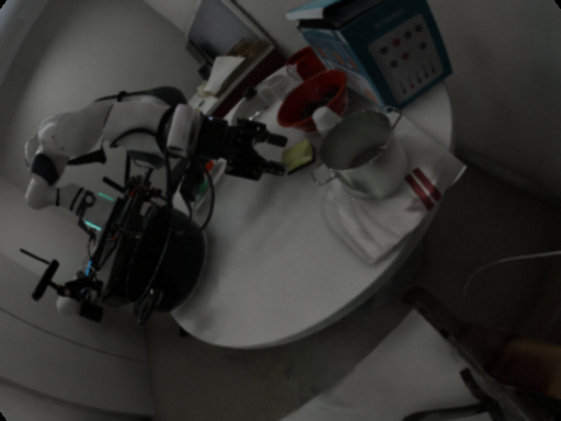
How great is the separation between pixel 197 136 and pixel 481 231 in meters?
1.027

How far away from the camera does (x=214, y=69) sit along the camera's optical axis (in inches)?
50.42

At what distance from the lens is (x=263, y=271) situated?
357 mm

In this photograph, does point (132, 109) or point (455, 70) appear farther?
point (455, 70)

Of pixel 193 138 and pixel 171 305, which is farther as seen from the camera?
pixel 171 305

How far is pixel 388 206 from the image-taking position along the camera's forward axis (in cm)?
25.7

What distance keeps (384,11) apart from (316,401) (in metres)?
0.627

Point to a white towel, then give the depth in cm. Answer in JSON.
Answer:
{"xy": [413, 193], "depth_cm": 24.2}

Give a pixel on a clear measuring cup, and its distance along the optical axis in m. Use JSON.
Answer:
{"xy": [284, 81], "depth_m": 0.480}

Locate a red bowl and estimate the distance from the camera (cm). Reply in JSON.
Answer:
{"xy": [311, 92], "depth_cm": 47.3}

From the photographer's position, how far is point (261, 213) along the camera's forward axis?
43.2 cm

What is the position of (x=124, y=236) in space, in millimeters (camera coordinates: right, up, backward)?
(-535, -88, -691)

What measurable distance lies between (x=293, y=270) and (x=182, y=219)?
0.268m

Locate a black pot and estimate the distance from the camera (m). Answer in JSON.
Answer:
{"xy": [167, 282], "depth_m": 0.395}

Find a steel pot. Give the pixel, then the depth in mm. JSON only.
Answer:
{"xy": [359, 150], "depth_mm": 319}

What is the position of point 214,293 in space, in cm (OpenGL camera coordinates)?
(-12.3, -15.3, -41.1)

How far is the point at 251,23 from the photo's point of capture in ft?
3.615

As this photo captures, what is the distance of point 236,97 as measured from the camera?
1297mm

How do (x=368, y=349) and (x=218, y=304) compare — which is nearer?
(x=218, y=304)

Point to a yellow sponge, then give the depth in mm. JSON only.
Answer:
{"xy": [298, 155], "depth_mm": 401}

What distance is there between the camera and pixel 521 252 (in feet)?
1.828

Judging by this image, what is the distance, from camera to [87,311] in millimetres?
733

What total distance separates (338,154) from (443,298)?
2.612 feet
